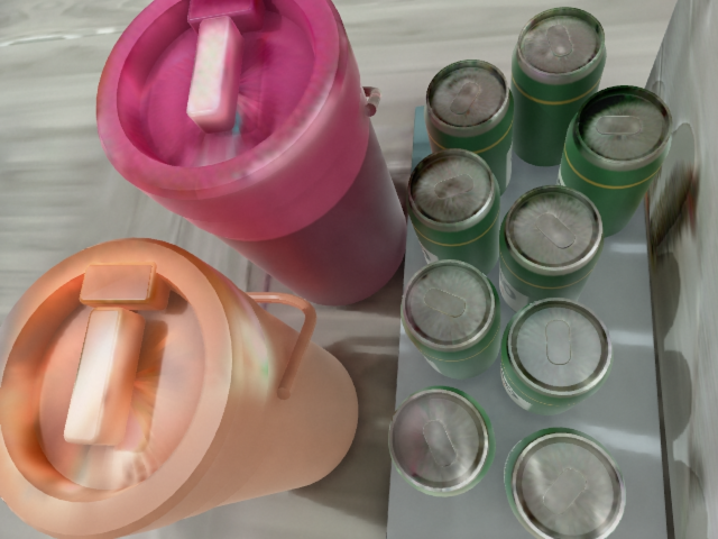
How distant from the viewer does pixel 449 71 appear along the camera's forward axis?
358 mm

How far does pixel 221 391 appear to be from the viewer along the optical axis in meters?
0.222

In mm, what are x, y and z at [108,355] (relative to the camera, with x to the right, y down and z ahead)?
(-107, 37, 235)

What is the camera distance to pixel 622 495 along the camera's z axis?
0.851ft

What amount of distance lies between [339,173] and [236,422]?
138 mm

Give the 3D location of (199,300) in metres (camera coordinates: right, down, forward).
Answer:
(-0.069, 0.013, 0.237)

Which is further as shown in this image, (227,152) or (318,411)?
(318,411)

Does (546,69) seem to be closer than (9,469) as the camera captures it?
No

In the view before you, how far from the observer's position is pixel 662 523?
13.75 inches

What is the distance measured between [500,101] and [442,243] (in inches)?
3.75

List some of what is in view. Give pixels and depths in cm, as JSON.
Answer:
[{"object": "green can", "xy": [535, 362], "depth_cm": 29.0}, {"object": "orange jug", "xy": [171, 386], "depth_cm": 24.3}]

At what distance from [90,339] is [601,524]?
25.0cm

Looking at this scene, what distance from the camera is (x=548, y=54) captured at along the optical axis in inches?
13.55

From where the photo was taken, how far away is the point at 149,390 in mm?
245

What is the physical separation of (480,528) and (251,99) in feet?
1.016

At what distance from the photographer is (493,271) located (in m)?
0.425

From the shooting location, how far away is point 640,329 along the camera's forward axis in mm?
388

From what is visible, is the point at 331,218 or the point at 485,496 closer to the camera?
the point at 331,218
